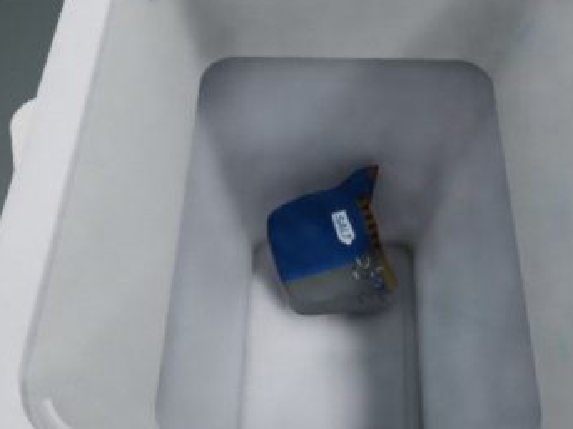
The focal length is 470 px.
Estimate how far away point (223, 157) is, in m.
0.34
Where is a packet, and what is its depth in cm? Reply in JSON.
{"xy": [360, 277], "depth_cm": 39.0}
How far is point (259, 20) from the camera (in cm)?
23.1
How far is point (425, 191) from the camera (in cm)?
38.9
